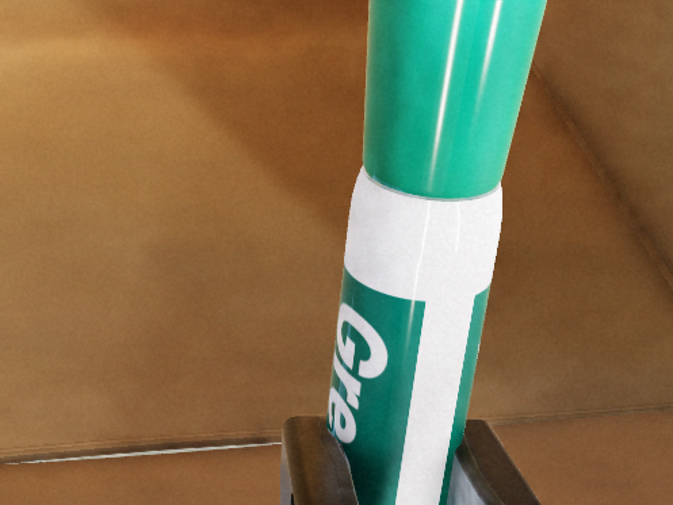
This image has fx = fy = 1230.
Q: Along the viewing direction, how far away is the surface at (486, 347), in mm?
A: 369 mm.
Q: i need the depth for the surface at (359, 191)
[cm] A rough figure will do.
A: 14 cm.
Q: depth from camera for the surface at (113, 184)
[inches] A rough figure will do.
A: 16 in.
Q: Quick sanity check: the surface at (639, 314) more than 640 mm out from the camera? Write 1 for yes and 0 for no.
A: 0
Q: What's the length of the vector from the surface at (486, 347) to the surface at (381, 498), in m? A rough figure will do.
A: 0.22 m.
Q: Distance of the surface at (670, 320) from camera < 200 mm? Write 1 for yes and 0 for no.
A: 0
